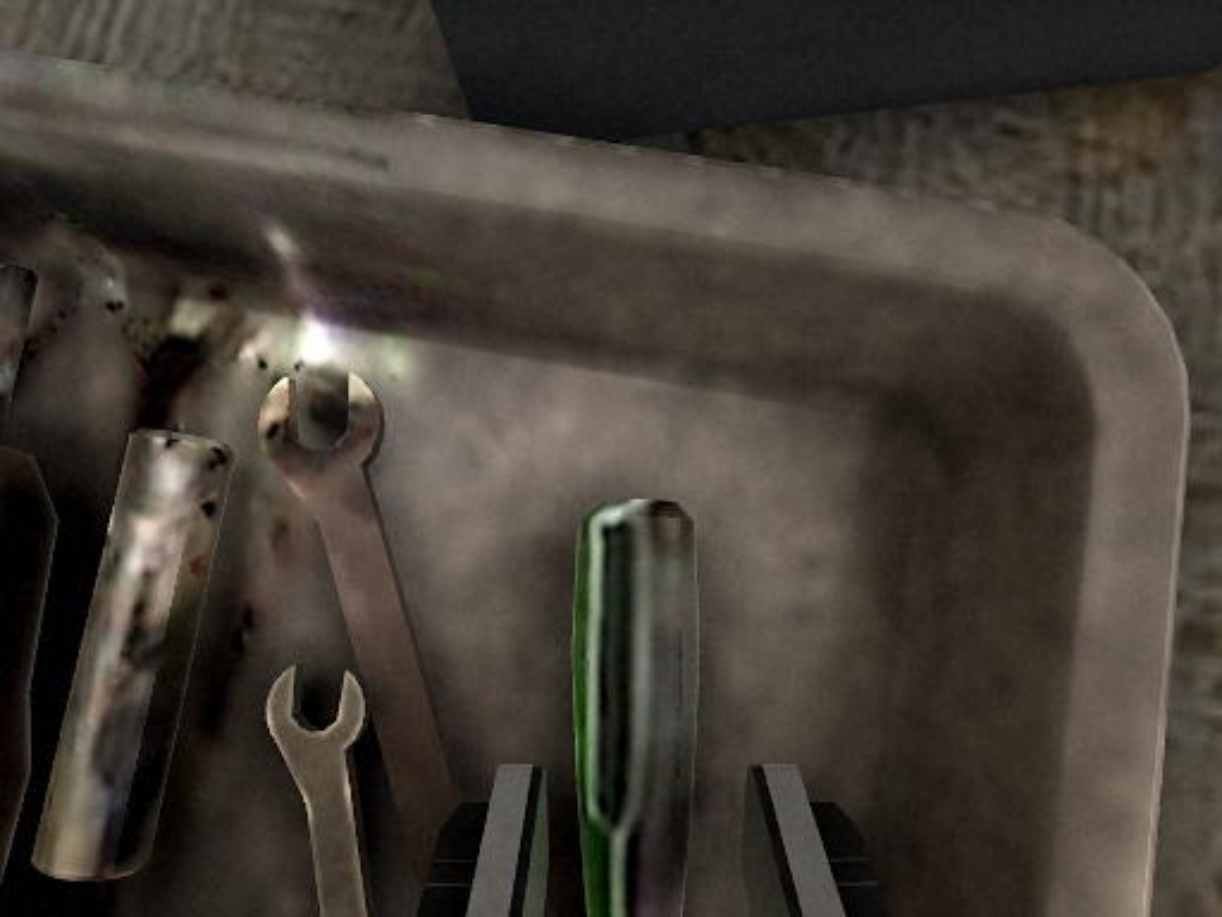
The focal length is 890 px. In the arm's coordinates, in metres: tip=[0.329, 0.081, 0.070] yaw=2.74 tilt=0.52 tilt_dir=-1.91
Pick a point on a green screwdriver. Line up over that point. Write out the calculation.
Green screwdriver: pixel (614, 762)
Going straight down, the gripper lands at: (647, 836)
Error right in the image ≈ -0.004 m
Error up in the image ≈ 0.010 m
Image right, in the arm's axes = (cos(yaw), sin(yaw)) = (cos(2.74), sin(2.74)) = (-0.920, 0.391)
Image up, in the arm's axes = (-sin(yaw), cos(yaw)) = (-0.391, -0.920)
Move = error right × image right + error up × image up = -0.004 × (-0.920, 0.391) + 0.010 × (-0.391, -0.920) = (0.000, -0.011) m
Target = tip + move = (0.329, 0.081) + (0.000, -0.011) = (0.329, 0.070) m
Distance to move = √(0.000² + (-0.011)²) = 0.011 m
Lined up already (within 0.02 m)? 0.011 < 0.02, so yes
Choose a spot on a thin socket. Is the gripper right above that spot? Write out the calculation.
Thin socket: pixel (125, 762)
Going straight down, the gripper lands at: (647, 836)
Error right in the image ≈ -0.082 m
Error up in the image ≈ 0.010 m
Image right, in the arm's axes = (cos(yaw), sin(yaw)) = (cos(2.74), sin(2.74)) = (-0.920, 0.391)
Image up, in the arm's axes = (-sin(yaw), cos(yaw)) = (-0.391, -0.920)
Move = error right × image right + error up × image up = -0.082 × (-0.920, 0.391) + 0.010 × (-0.391, -0.920) = (0.072, -0.041) m
Target = tip + move = (0.329, 0.081) + (0.072, -0.041) = (0.401, 0.040) m
Distance to move = √(0.072² + (-0.041)²) = 0.083 m
Lined up (within 0.02 m)? 0.083 ≥ 0.02, so no
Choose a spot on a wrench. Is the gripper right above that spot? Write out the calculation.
Wrench: pixel (340, 803)
Going straight down, the gripper lands at: (647, 836)
Error right in the image ≈ -0.050 m
Error up in the image ≈ 0.002 m
Image right, in the arm's axes = (cos(yaw), sin(yaw)) = (cos(2.74), sin(2.74)) = (-0.920, 0.391)
Image up, in the arm's axes = (-sin(yaw), cos(yaw)) = (-0.391, -0.920)
Move = error right × image right + error up × image up = -0.050 × (-0.920, 0.391) + 0.002 × (-0.391, -0.920) = (0.045, -0.021) m
Target = tip + move = (0.329, 0.081) + (0.045, -0.021) = (0.374, 0.060) m
Distance to move = √(0.045² + (-0.021)²) = 0.050 m
Lined up (within 0.02 m)? 0.050 ≥ 0.02, so no
